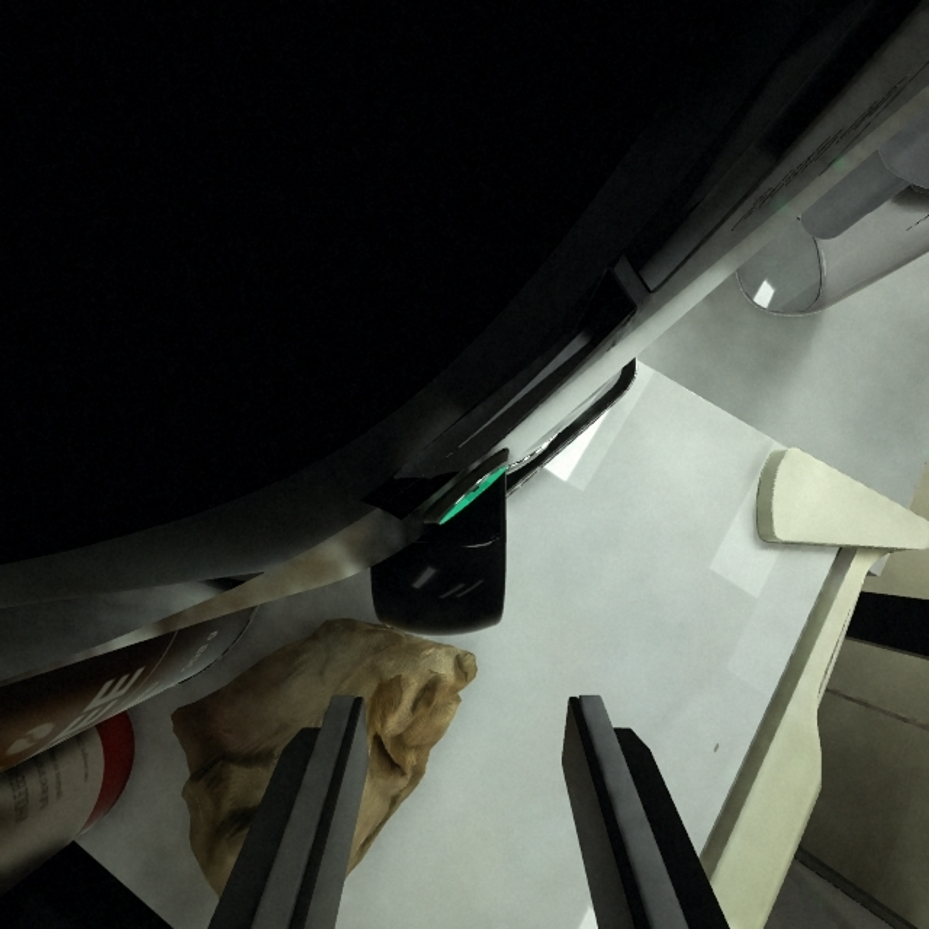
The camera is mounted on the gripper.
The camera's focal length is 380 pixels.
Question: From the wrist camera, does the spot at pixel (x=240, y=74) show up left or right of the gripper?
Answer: left

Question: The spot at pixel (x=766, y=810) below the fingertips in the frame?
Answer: yes

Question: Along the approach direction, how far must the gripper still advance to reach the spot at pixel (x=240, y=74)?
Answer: 0.013m

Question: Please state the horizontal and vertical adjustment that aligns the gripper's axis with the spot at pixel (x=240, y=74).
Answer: left: 0.037m, up: 0.125m

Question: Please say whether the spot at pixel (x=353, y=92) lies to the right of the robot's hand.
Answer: no

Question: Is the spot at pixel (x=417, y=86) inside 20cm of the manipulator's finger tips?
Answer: yes

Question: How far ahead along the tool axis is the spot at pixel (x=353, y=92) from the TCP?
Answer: 0.011m

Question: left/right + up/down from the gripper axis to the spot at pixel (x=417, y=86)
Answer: left: 0.008m, up: 0.123m

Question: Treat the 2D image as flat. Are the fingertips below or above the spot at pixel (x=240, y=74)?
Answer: below

